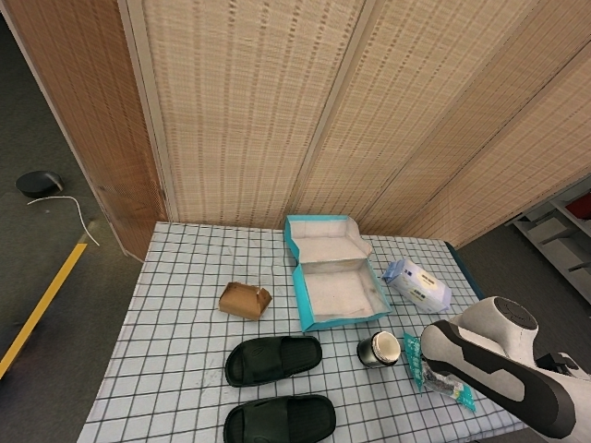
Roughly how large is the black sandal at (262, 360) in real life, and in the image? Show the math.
Actual span ≈ 27.5 cm
Endpoints: (224, 368), (322, 349)
Span in the image = √((322 − 224)² + (368 − 349)²) = 100 px
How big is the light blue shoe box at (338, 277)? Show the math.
Actual span ≈ 42.6 cm
Endpoints: (327, 215), (347, 324)
Span in the image = √((347 − 327)² + (324 − 215)²) = 111 px
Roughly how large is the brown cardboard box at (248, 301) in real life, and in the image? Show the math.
Actual span ≈ 13.5 cm
Endpoints: (221, 294), (267, 306)
Span in the image = √((267 − 221)² + (306 − 294)²) = 48 px
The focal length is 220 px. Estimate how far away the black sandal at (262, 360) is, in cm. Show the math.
Depth = focal length × actual span ÷ span in the image = 220 × 27.5 ÷ 100 = 60.5 cm
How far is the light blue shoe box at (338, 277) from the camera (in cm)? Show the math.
Depth = focal length × actual span ÷ span in the image = 220 × 42.6 ÷ 111 = 84.4 cm
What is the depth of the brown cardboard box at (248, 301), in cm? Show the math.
Depth = focal length × actual span ÷ span in the image = 220 × 13.5 ÷ 48 = 61.9 cm
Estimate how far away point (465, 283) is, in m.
1.006
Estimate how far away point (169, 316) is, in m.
0.611
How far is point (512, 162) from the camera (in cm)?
110.9
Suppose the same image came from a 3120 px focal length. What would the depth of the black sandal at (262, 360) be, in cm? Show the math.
Depth = focal length × actual span ÷ span in the image = 3120 × 27.5 ÷ 100 = 858.0 cm
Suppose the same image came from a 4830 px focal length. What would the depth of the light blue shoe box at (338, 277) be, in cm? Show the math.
Depth = focal length × actual span ÷ span in the image = 4830 × 42.6 ÷ 111 = 1853.7 cm
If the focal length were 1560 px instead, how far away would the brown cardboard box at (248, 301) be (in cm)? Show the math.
Depth = focal length × actual span ÷ span in the image = 1560 × 13.5 ÷ 48 = 438.8 cm
